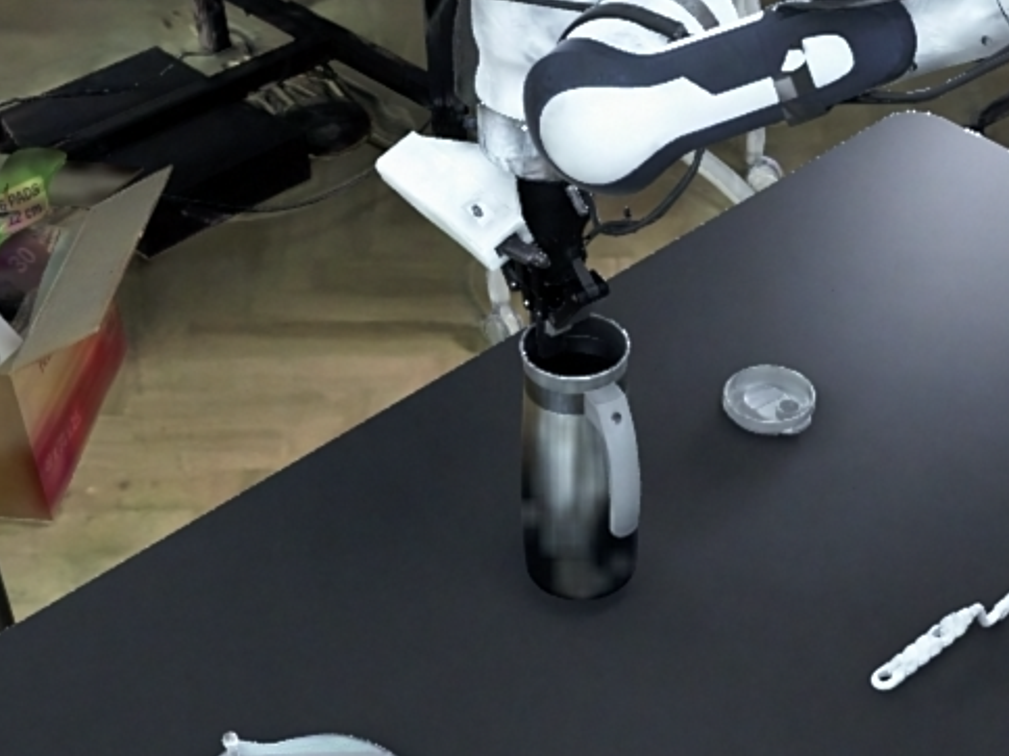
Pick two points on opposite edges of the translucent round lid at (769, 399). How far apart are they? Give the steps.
Physical span ≈ 8.6 cm
Opposite edges: (723, 399), (814, 399)
Span in the image = 814 − 723 = 91 px
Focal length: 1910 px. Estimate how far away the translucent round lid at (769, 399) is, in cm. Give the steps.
Depth = focal length × physical span / span in the image = 1910 × 8.6 / 91 = 180.5 cm
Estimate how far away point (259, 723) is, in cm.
149.9
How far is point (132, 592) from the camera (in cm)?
159.5
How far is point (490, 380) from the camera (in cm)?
181.6
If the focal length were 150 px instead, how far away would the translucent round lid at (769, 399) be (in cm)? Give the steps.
Depth = focal length × physical span / span in the image = 150 × 8.6 / 91 = 14.2 cm
